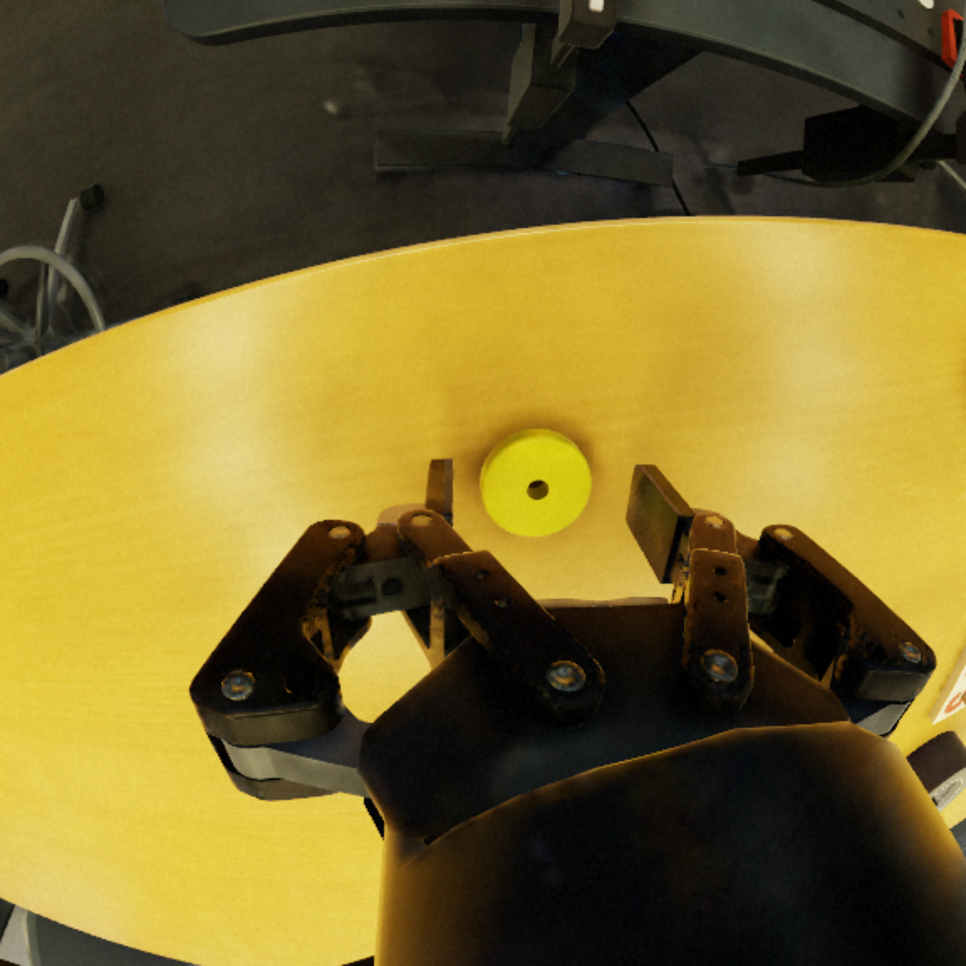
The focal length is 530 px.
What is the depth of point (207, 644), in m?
0.218
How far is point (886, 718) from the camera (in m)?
0.074
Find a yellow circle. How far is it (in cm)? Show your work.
Pixel: (529, 451)
Edges: (479, 483), (592, 483)
Apparent size = 592 - 479 = 113 px
Actual size: about 3.8 cm
Distance from the camera = focal length * actual size / apparent size = 530 * 3.8 / 113 = 17.8 cm
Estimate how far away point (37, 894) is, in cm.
50.4
